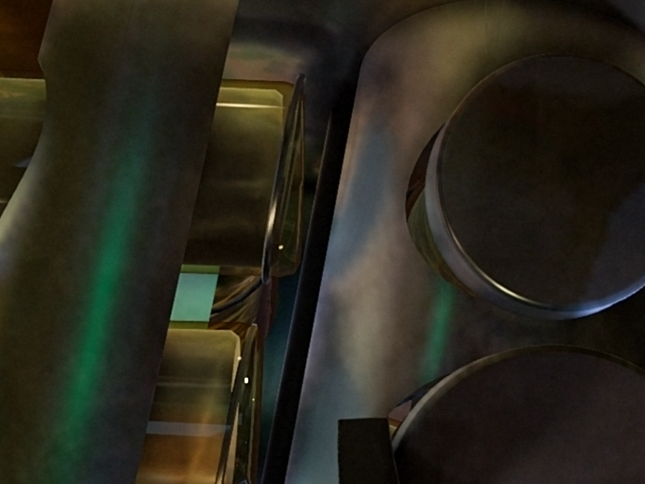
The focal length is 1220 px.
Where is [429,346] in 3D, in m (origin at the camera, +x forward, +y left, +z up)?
(0.223, -0.020, -0.019)

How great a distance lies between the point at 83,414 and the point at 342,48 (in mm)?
107

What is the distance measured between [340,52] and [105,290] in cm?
8.9

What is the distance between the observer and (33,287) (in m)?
0.225

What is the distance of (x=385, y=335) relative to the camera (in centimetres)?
22.9

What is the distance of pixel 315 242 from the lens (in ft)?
0.959

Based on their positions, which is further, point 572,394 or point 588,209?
point 588,209

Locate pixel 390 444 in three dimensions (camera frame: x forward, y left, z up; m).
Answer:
(0.151, -0.009, -0.025)

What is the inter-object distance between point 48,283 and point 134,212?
0.82 inches

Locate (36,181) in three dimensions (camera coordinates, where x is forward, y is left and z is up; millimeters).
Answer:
(235, 55, 12)

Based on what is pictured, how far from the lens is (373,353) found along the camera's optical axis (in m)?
0.230

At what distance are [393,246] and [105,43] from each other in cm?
6.8

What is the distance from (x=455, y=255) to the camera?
20.9cm

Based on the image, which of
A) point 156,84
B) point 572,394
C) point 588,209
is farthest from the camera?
point 156,84

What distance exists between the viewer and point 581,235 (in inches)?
8.12

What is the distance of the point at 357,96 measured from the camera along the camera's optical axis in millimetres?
273

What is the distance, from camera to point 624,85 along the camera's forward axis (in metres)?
0.211

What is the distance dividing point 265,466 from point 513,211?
102 mm

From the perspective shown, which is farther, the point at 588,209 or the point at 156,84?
the point at 156,84

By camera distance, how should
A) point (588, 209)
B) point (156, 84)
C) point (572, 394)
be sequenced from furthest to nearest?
point (156, 84) → point (588, 209) → point (572, 394)

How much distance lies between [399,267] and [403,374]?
0.071ft

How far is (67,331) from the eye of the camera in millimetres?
218
